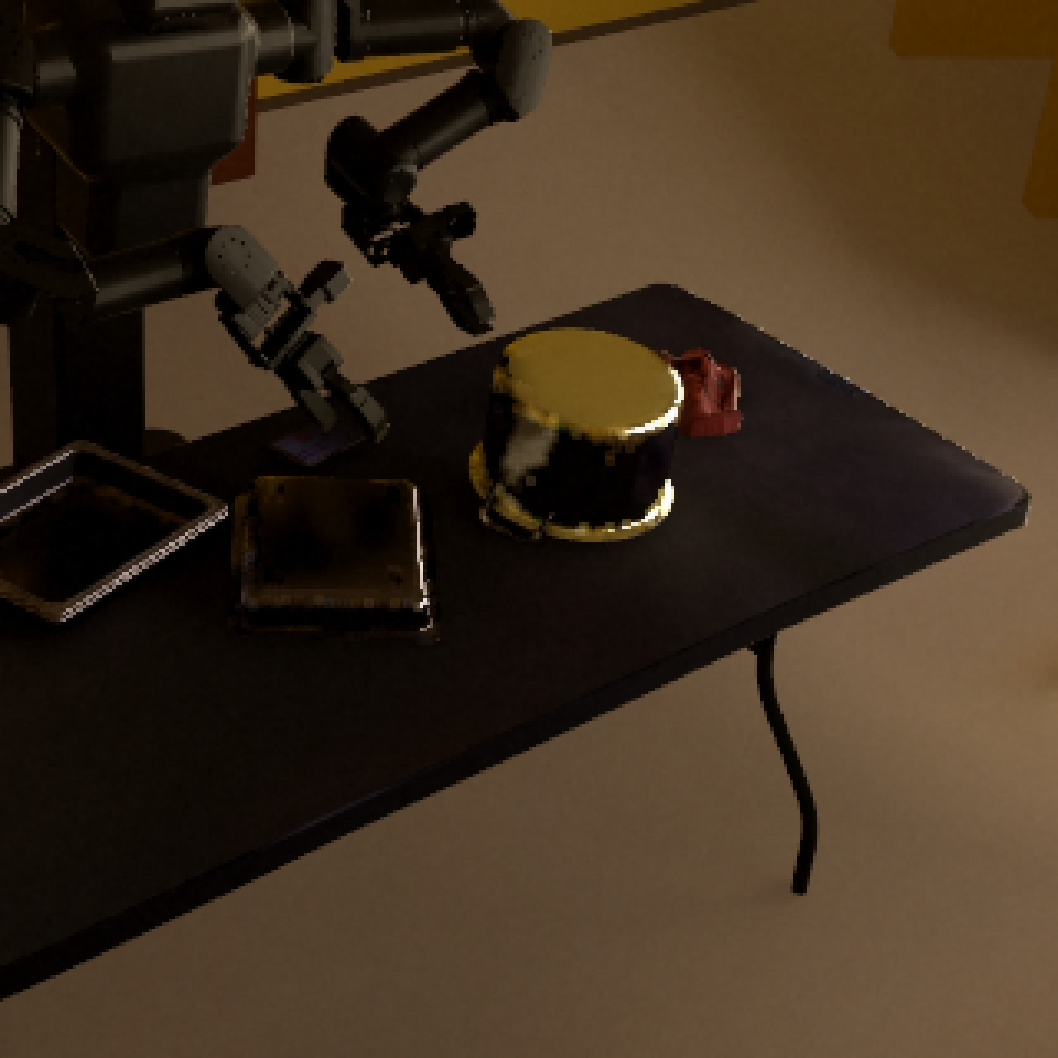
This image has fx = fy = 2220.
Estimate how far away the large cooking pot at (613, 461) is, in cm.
309.3
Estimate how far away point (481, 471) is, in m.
2.960
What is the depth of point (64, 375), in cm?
327.0
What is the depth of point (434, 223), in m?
3.091
